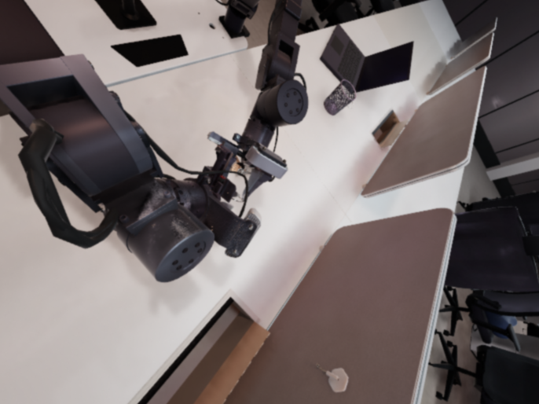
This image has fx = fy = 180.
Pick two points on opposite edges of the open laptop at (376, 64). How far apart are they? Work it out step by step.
True size ~ 40.4 cm
Endpoints: (323, 52), (410, 72)
Apparent size = sqrt((410 - 323)**2 + (72 - 52)**2) = 89 px
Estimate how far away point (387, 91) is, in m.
1.156
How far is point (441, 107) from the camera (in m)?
0.978
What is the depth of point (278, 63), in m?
0.317
